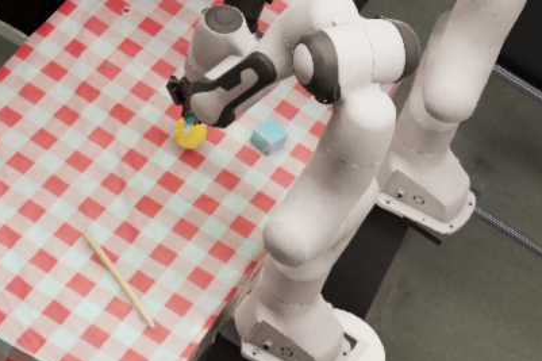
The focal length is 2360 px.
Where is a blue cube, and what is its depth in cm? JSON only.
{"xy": [266, 131], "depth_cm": 459.8}
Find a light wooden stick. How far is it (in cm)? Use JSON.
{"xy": [93, 248], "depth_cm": 433.3}
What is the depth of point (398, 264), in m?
4.81
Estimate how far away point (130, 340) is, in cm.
423.9
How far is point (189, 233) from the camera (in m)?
4.43
